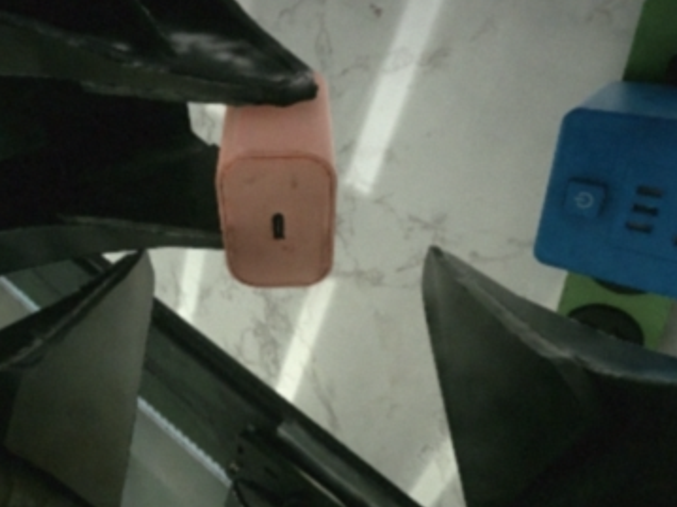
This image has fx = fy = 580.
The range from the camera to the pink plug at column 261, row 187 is 133 millimeters.
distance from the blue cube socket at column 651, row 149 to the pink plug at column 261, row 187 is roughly 136 millimeters
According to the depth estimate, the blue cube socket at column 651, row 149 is 199 millimeters from the camera.
